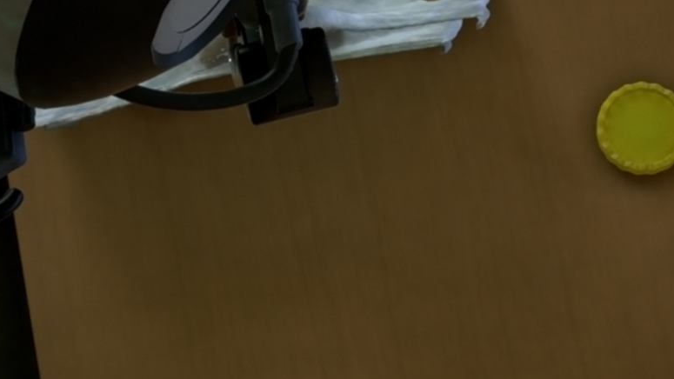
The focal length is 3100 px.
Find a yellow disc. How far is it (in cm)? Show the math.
Position in the image: (650, 123)
Edge pixels: (643, 81), (643, 173)
Apparent span = 173 − 81 = 92 px
Real span ≈ 3.3 cm
Distance from the camera = focal length × real span / apparent span = 3100 × 3.3 / 92 = 111.2 cm
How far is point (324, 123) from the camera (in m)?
1.074
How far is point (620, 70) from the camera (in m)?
1.080
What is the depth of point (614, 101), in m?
1.071
